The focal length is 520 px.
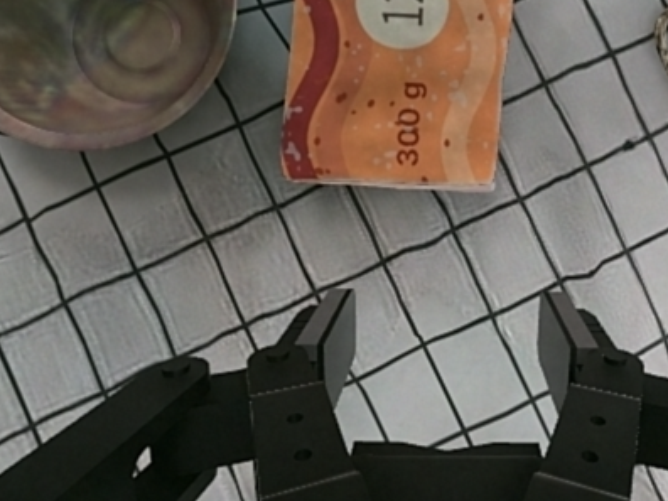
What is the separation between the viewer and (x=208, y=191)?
0.954 feet

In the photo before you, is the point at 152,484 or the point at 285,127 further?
the point at 285,127

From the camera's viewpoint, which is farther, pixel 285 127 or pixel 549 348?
pixel 285 127

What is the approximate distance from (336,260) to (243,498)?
0.13 m

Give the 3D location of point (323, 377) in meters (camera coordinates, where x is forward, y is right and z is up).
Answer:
(0.127, 0.001, -0.028)

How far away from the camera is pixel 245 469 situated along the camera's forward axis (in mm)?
295

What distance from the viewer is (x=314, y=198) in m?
0.28

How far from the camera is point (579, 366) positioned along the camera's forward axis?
11.1 centimetres

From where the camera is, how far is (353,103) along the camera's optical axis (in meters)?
0.22

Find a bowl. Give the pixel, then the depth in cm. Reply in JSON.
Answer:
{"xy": [98, 12], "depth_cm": 29.8}

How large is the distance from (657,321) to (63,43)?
0.34m

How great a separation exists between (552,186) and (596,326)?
13.7cm

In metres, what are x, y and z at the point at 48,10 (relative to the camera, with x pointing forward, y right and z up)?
(0.296, -0.136, 0.124)

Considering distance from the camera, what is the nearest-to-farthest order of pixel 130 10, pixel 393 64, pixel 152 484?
pixel 152 484 < pixel 393 64 < pixel 130 10

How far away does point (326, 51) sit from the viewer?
0.22 m

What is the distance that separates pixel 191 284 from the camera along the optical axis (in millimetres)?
296

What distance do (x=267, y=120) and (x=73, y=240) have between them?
0.12 m

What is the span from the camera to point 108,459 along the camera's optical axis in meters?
0.10
